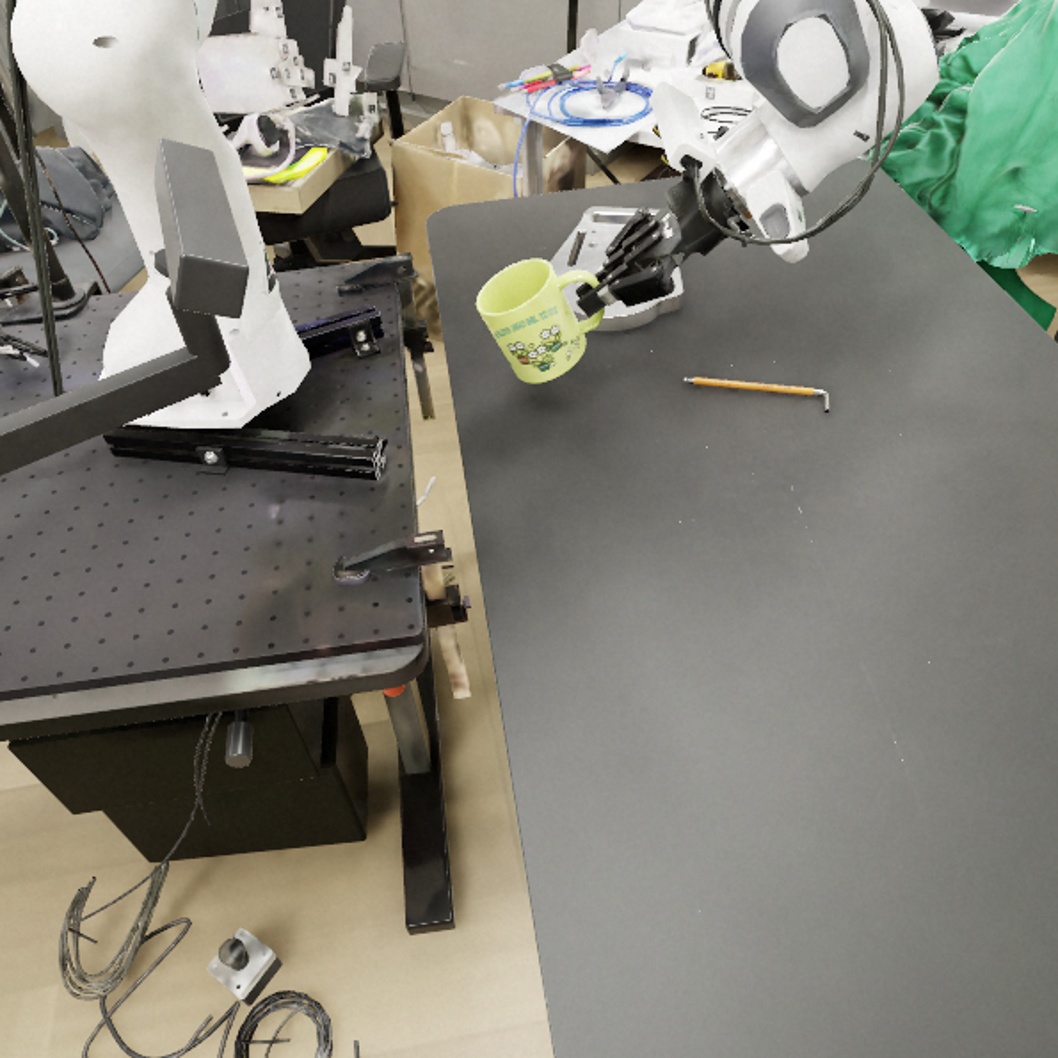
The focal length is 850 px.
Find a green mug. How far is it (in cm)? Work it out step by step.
Pixel: (527, 342)
Edge pixels: (517, 261), (577, 362)
Apparent size = √((577 - 517)² + (362 - 261)²) = 117 px
Actual size ≈ 12.2 cm
Depth = focal length · actual size / apparent size = 850 · 12.2 / 117 = 88.6 cm
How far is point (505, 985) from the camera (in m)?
1.269
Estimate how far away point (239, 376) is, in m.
0.822
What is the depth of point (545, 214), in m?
1.263
